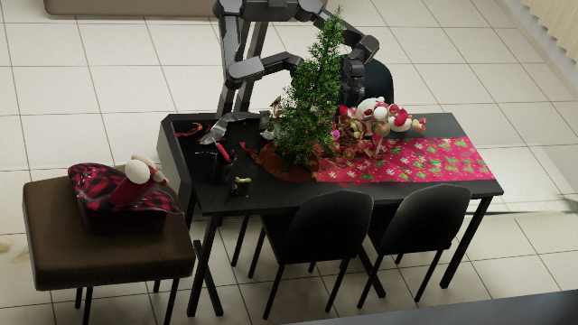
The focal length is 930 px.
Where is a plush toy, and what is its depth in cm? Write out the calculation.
Position in the image: (134, 189)
Endpoints: (131, 203), (152, 161)
Size in pixels = √((152 − 131)² + (203 − 161)²) = 47 px
Real size ≈ 20.1 cm
Distance from the camera = focal length × real size ÷ size in pixels = 930 × 20.1 ÷ 47 = 397.7 cm
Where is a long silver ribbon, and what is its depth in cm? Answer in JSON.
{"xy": [219, 134], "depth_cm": 434.5}
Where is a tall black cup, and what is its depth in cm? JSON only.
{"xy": [221, 171], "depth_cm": 410.6}
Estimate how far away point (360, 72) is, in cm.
426.2
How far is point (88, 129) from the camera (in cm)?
537.4
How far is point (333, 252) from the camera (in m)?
4.39
